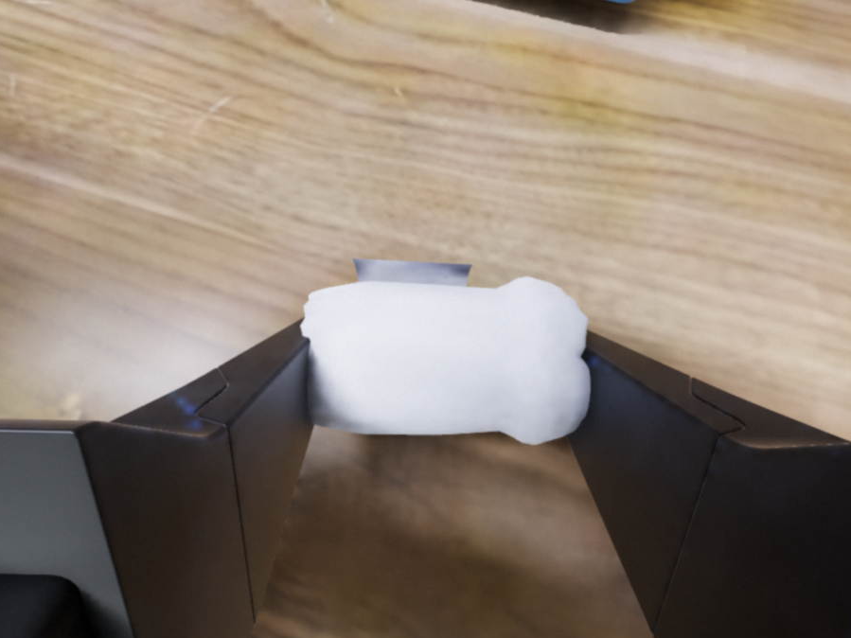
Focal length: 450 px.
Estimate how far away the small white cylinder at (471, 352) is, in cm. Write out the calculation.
Real size ≈ 5.1 cm
Opposite edges: (310, 342), (582, 359)
Size in the image = √((582 - 310)² + (359 - 342)²) = 273 px
Distance from the camera = focal length · real size / size in the image = 450 · 5.1 / 273 = 8.4 cm
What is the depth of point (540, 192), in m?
0.143
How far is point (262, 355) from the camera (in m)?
0.079
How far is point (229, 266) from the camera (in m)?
0.136
